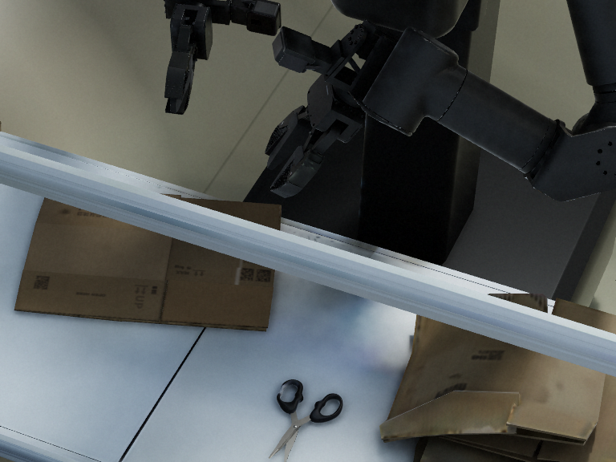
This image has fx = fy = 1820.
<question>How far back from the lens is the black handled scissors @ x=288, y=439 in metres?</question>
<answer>2.25m</answer>
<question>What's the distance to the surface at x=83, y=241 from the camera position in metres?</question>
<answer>2.48m</answer>
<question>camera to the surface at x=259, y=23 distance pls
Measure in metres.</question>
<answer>2.75m</answer>
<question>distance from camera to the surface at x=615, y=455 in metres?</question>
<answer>2.13m</answer>
